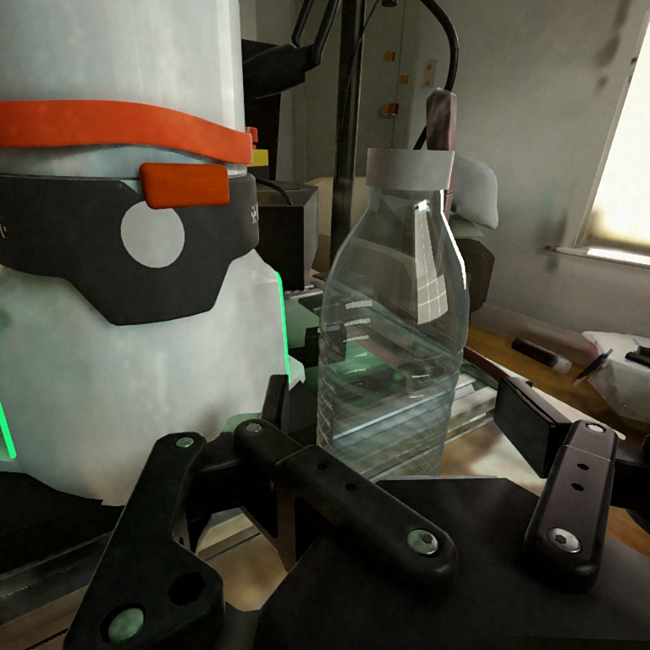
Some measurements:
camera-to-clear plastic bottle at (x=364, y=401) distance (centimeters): 14
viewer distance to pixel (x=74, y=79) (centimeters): 12
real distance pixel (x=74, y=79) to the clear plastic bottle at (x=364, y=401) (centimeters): 14
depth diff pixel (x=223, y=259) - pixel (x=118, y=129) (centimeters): 4
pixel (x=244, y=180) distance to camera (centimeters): 17
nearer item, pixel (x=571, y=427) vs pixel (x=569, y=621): pixel (x=569, y=621)
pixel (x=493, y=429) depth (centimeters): 30
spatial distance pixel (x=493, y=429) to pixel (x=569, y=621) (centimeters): 26
